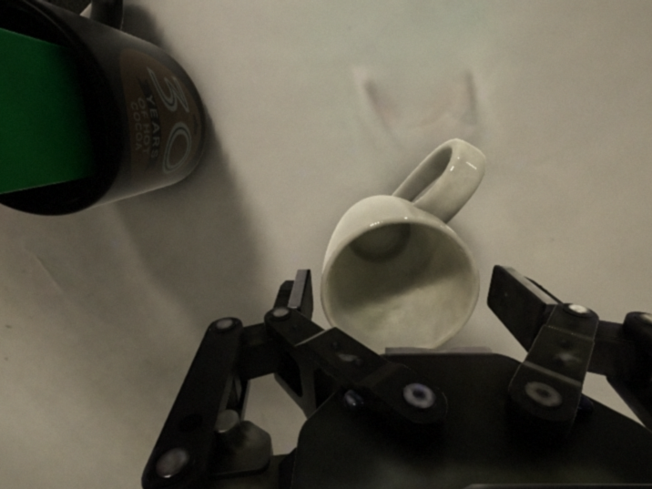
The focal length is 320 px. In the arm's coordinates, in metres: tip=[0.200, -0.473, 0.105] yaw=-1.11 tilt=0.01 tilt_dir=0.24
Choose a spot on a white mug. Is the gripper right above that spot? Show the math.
White mug: at (391, 275)
Going straight down, the gripper lands at: (381, 233)
Error right in the picture ≈ 0.004 m
Error up in the picture ≈ -0.023 m
Picture right, in the arm's axes = (cos(yaw), sin(yaw)) = (cos(-1.11), sin(-1.11)) = (0.445, -0.896)
Picture up, in the arm's axes = (-sin(yaw), cos(yaw)) = (0.896, 0.445)
Move = error right · picture right + error up · picture up = 0.004 · (0.445, -0.896) + (-0.023) · (0.896, 0.445) = (-0.019, -0.014) m
Goal = tip + move = (0.200, -0.473) + (-0.019, -0.014) = (0.181, -0.487) m
Distance to move = √((-0.019)² + (-0.014)²) = 0.024 m
Lined up (within 0.02 m)? 0.024 ≥ 0.02, so no
